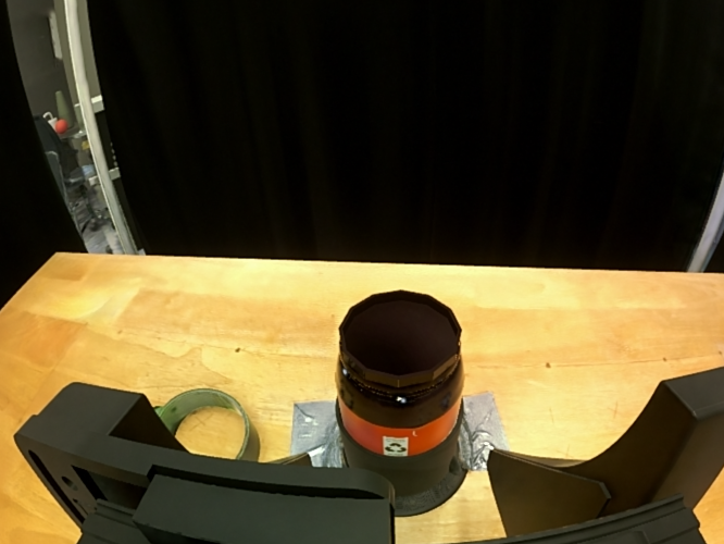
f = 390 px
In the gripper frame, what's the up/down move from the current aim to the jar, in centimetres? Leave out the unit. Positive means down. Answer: -2.5
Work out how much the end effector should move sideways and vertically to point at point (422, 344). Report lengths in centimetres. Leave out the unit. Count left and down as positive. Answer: -1.1, -2.7
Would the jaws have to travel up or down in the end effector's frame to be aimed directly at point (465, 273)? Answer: down
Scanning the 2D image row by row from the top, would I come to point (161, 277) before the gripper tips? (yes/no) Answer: Yes
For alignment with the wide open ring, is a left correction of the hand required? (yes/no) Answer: Yes
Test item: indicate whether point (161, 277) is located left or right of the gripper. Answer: left
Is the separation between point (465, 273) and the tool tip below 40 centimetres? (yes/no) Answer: Yes
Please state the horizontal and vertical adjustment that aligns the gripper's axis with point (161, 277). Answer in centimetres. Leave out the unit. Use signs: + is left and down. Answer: 29.9, 4.7
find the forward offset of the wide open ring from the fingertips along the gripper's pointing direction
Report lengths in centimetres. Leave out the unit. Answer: 11.6
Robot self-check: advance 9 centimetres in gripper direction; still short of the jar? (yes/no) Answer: No
